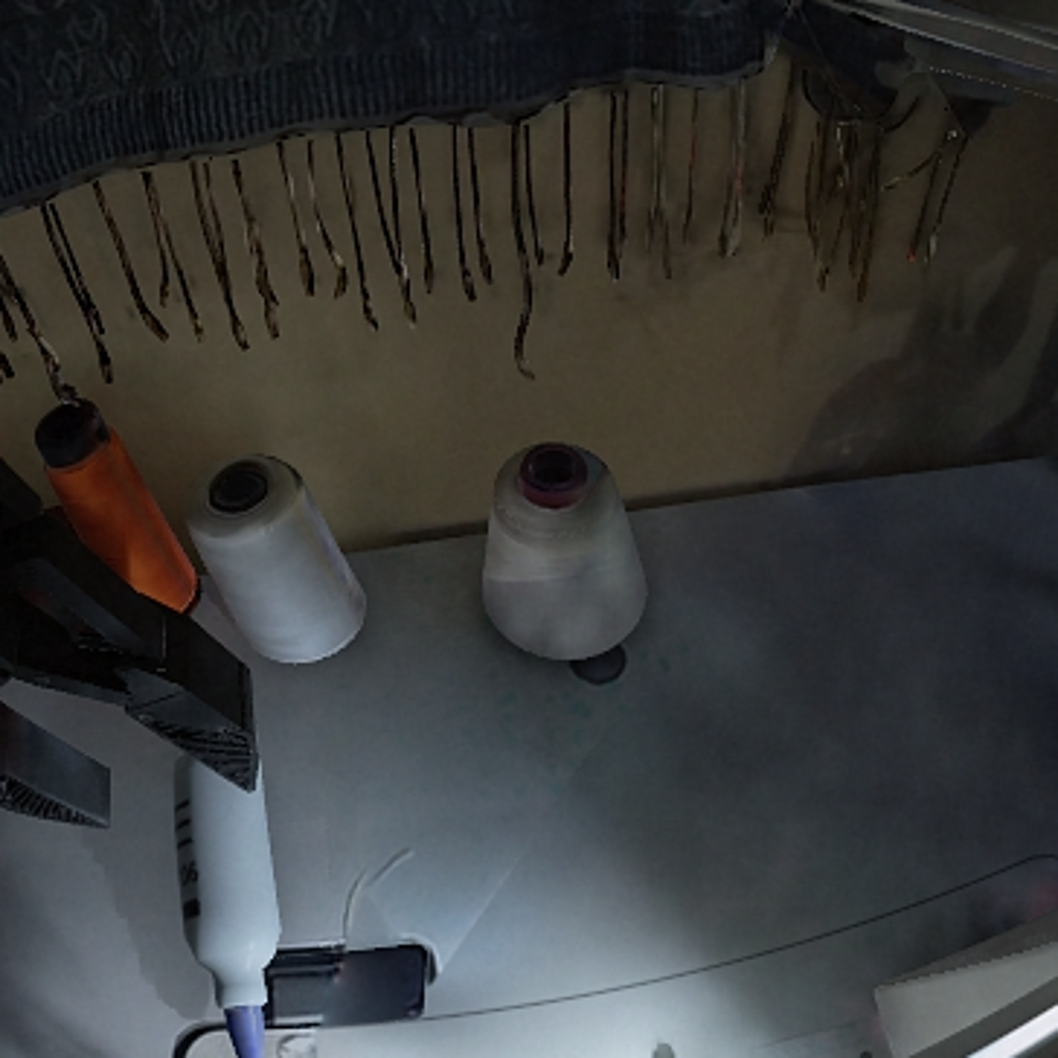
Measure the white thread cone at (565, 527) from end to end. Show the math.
Physical span ≈ 9.7 cm
Endpoints: (565, 444), (565, 659)
Apparent span = 659 − 444 = 215 px
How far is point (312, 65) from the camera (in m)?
0.19
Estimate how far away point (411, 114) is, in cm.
21.1
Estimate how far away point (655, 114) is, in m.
0.23
